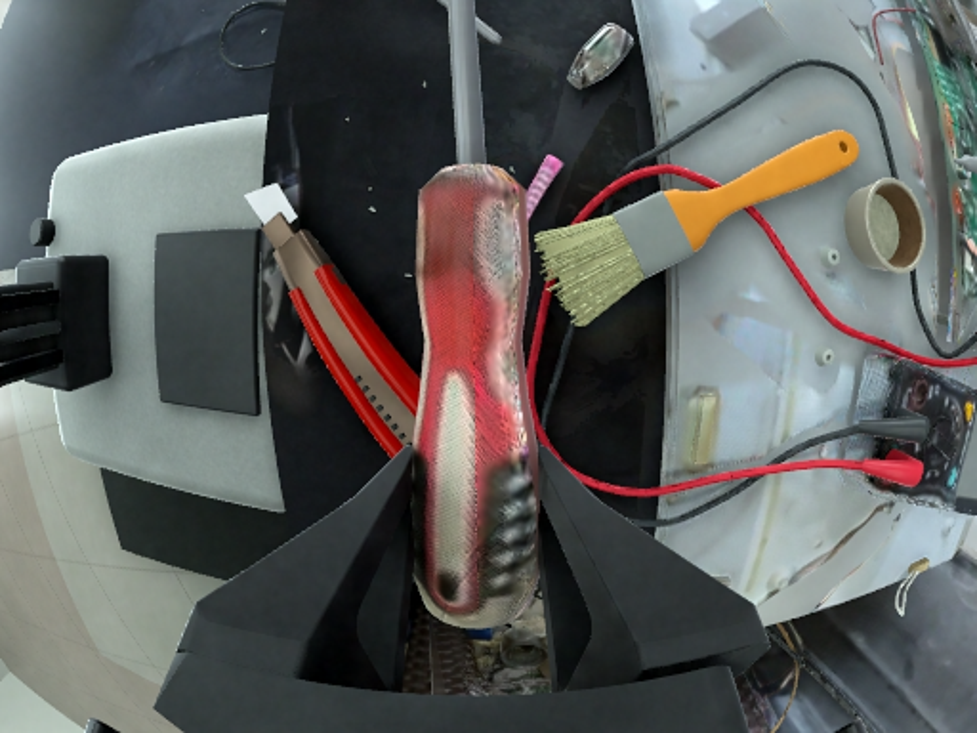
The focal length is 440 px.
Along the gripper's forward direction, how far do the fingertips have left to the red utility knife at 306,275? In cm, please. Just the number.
9.3
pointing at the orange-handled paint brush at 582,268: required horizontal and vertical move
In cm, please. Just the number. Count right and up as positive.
4.3, 3.1
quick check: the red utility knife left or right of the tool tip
left
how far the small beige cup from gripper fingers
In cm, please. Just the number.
24.0
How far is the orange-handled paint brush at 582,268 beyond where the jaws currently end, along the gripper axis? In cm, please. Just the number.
7.7
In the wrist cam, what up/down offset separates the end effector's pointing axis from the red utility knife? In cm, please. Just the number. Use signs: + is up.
2.6
